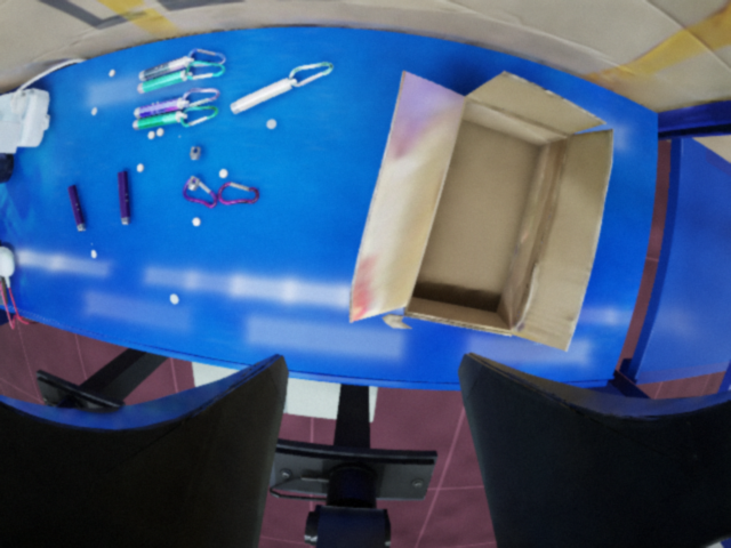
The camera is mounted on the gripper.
1. Distance, the purple mini flashlight at (x=139, y=111) to the white power strip at (x=27, y=110) in mm? Just the number.
220
2. Depth of the brown cardboard box at (x=483, y=249) from the viewer in mm? Just the number.
332
3. Need depth of the white mini flashlight at (x=268, y=91) from the camera. Measure in mm. Just the number.
289
4. Report the depth value at the dark grey mini flashlight at (x=159, y=70). Measure in mm. Just the number.
278
5. Find the real distance, not the image one, between the spot at (x=562, y=354) and the spot at (x=292, y=112). Measure in mm. Just the number.
423
6. Which sits further from the lens, the spot at (x=147, y=285) or the spot at (x=294, y=5)?
spot at (x=147, y=285)
7. nearer the camera? the spot at (x=226, y=2) or the spot at (x=562, y=354)
spot at (x=226, y=2)
